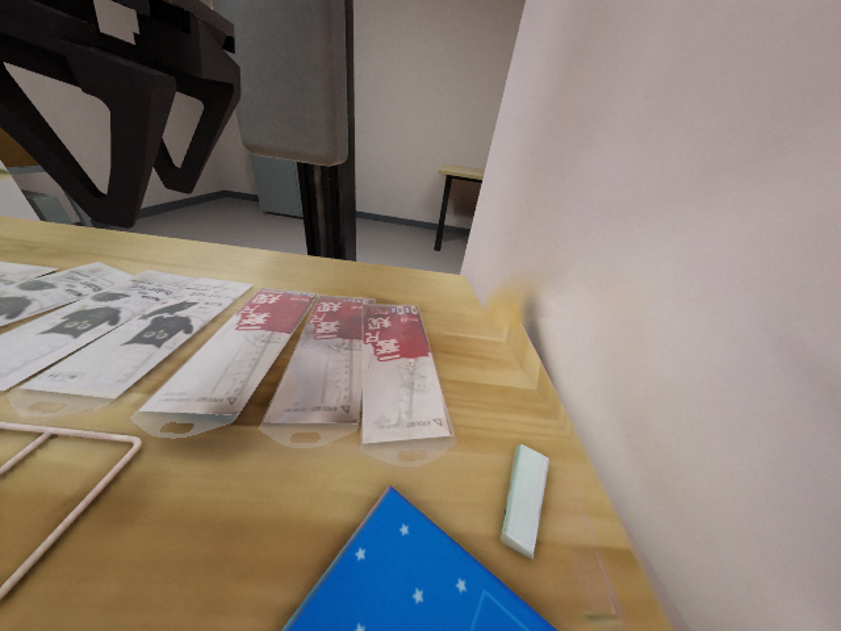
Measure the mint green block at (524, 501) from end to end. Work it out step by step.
True size ≈ 7.3 cm
Edges: (516, 550), (533, 449)
Apparent size = √((533 - 516)² + (550 - 449)²) = 102 px
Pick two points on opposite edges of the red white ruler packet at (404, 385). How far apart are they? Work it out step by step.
True size ≈ 8.2 cm
Edges: (361, 385), (440, 385)
Apparent size = 440 - 361 = 79 px
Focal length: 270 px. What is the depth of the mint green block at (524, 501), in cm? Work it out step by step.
Distance from the camera = focal length × true size / apparent size = 270 × 7.3 / 102 = 19.3 cm
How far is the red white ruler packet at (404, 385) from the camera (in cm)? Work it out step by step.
Distance from the camera = focal length × true size / apparent size = 270 × 8.2 / 79 = 28.0 cm
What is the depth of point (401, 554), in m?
0.160
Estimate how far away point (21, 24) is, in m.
0.081
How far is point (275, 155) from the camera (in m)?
0.463
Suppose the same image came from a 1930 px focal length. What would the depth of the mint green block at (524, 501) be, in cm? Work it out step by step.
Distance from the camera = focal length × true size / apparent size = 1930 × 7.3 / 102 = 138.1 cm
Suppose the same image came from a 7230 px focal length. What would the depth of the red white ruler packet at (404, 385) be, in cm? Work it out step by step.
Distance from the camera = focal length × true size / apparent size = 7230 × 8.2 / 79 = 750.5 cm
